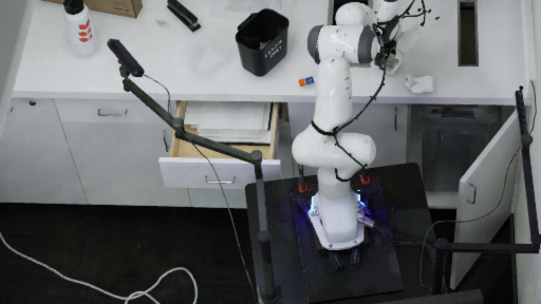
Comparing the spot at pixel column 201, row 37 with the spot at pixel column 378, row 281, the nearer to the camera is the spot at pixel column 378, row 281.
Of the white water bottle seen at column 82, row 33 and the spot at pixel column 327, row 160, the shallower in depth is the spot at pixel column 327, row 160.
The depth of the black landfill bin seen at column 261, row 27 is 4.4 m.
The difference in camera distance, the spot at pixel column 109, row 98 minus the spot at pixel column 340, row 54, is 0.8 m.
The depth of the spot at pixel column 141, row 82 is 4.4 m.
